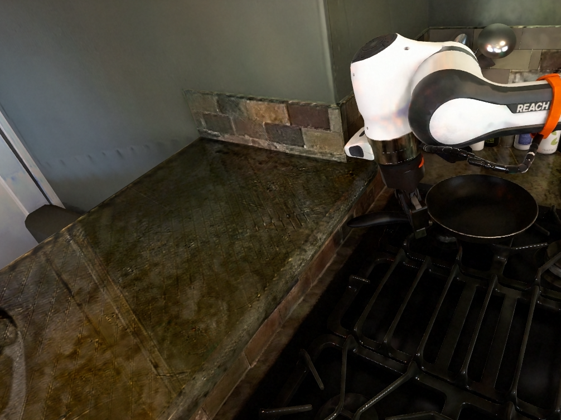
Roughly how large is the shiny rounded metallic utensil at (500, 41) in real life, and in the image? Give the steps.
Physical size ≈ 8.7 cm
Endpoints: (478, 37), (515, 45)
Size in the image = √((515 - 478)² + (45 - 37)²) = 38 px
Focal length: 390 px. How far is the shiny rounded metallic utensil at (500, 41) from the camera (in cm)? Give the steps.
Depth = focal length · physical size / size in the image = 390 · 8.7 / 38 = 89.3 cm
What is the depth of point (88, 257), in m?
0.668
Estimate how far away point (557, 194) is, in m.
0.894
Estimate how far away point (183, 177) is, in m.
0.838
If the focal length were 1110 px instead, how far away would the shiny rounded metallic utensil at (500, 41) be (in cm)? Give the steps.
Depth = focal length · physical size / size in the image = 1110 · 8.7 / 38 = 254.1 cm
